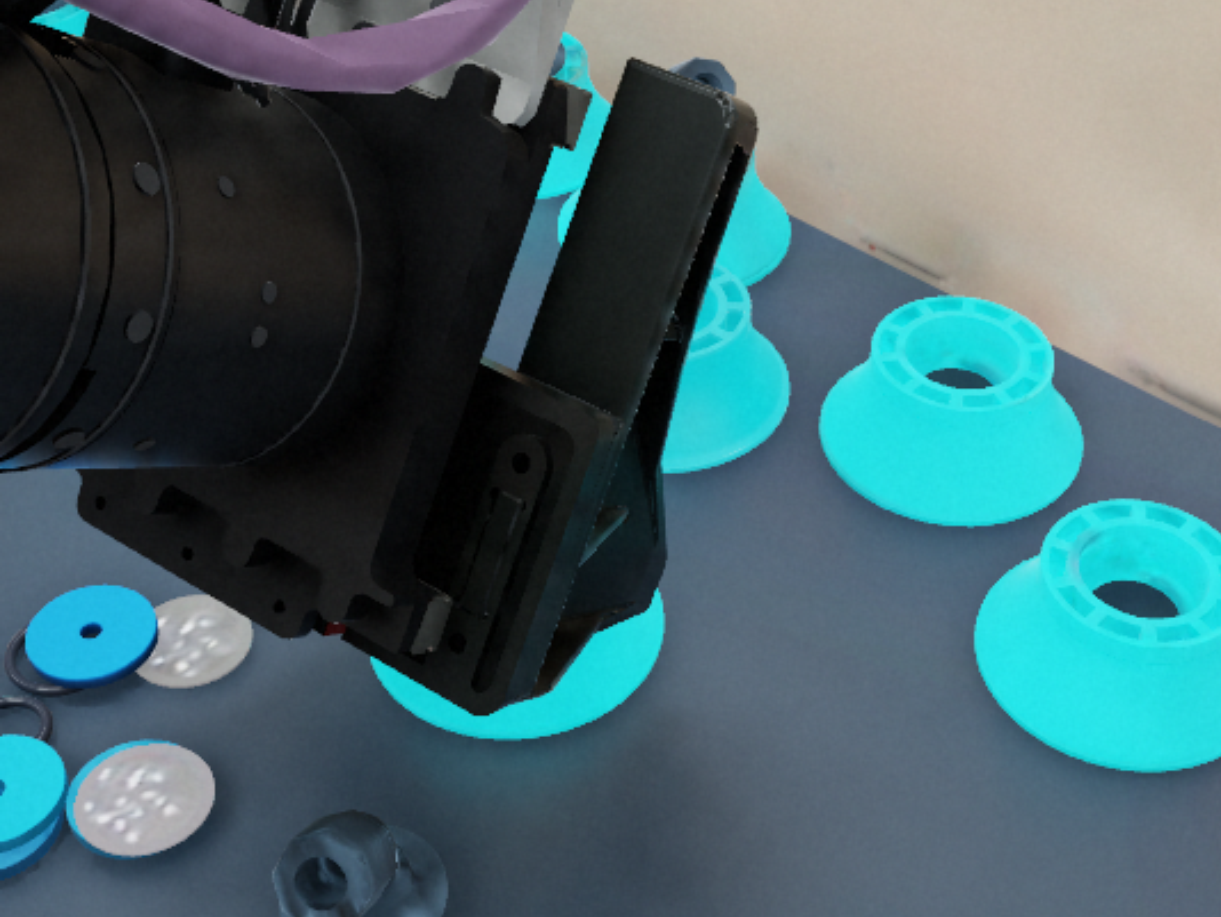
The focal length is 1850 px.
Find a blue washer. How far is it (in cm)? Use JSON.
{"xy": [106, 662], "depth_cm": 37.6}
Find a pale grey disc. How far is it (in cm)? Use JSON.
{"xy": [147, 810], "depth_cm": 35.1}
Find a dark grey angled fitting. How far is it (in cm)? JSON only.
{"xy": [341, 876], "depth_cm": 32.0}
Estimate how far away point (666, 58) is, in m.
0.533
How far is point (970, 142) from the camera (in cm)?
47.6
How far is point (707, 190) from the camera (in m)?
0.271
